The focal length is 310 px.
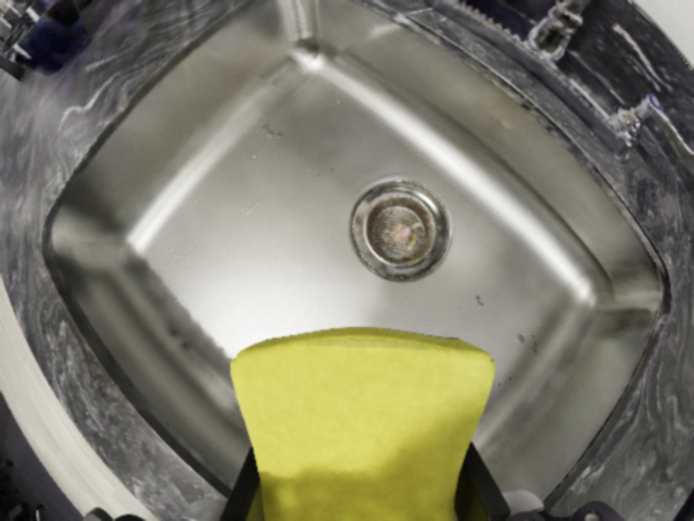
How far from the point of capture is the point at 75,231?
23.7 cm

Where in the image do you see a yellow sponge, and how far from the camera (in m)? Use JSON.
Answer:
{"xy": [358, 430], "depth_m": 0.074}

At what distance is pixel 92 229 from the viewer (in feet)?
0.863

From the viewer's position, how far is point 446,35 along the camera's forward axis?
208mm

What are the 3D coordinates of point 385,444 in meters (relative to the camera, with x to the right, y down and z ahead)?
(0.011, 0.050, 0.072)

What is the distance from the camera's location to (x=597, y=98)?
0.578 feet

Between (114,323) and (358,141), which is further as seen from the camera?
(358,141)

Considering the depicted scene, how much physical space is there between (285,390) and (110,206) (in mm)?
334

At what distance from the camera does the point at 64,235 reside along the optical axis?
0.725 ft

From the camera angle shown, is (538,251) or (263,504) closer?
(263,504)

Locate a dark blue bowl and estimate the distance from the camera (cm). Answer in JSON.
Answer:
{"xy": [71, 52], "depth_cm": 21.0}

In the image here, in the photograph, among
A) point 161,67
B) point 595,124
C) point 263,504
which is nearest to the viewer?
point 263,504

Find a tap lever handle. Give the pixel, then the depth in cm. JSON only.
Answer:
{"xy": [647, 103], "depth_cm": 13.7}

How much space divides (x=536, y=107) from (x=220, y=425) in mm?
397

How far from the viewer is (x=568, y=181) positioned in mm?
235

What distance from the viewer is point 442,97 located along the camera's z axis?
0.281m

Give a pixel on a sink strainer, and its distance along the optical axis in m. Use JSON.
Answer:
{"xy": [410, 210], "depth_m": 0.355}

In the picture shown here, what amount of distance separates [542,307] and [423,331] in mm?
157

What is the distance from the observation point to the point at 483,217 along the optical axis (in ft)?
1.093

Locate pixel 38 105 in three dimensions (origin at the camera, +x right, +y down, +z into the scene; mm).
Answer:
(-403, -203, 212)

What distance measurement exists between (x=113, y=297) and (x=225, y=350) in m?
0.140
